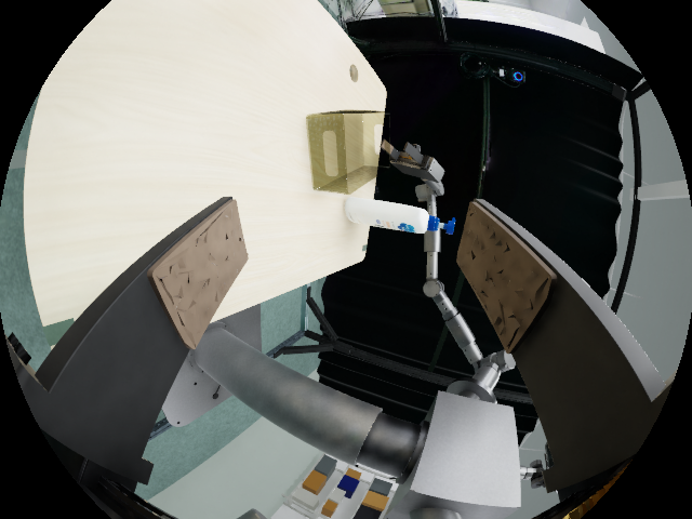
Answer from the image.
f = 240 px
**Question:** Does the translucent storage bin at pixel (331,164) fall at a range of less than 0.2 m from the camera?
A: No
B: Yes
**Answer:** A

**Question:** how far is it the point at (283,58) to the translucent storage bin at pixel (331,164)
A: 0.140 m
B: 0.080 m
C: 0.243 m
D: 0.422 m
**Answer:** C

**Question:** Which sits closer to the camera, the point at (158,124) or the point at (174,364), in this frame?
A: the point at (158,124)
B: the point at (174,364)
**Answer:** B

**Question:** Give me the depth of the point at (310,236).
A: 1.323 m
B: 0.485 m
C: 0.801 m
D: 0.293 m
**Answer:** B

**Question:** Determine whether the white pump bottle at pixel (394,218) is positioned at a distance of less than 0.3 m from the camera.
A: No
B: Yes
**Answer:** A

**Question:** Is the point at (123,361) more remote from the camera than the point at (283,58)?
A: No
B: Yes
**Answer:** A

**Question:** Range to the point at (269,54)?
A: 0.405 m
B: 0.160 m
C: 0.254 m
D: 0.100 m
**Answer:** C

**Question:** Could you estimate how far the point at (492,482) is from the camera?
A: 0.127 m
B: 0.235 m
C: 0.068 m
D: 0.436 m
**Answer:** B

